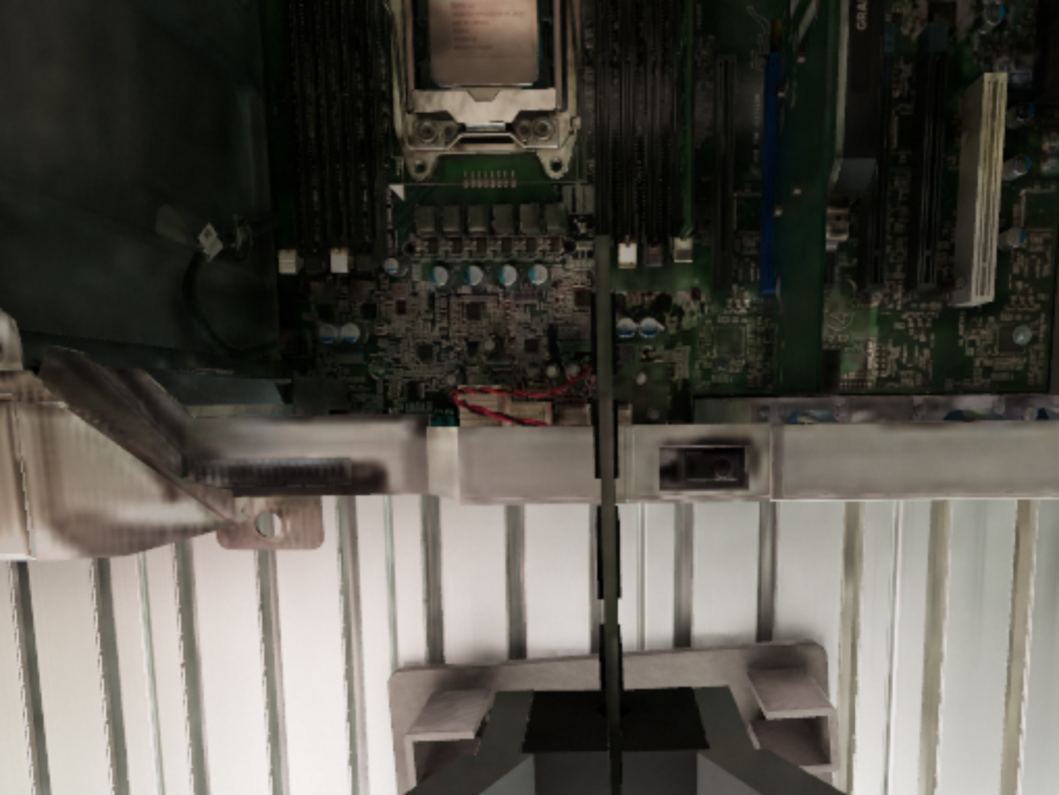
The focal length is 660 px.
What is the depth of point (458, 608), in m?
0.32
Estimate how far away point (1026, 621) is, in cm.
31.5
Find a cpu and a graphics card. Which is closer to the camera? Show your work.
Cpu: pixel (479, 15), depth ≈ 25.9 cm
Graphics card: pixel (829, 140), depth ≈ 20.2 cm
Depths: 20.2 < 25.9
Answer: graphics card
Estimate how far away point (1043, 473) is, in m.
0.14
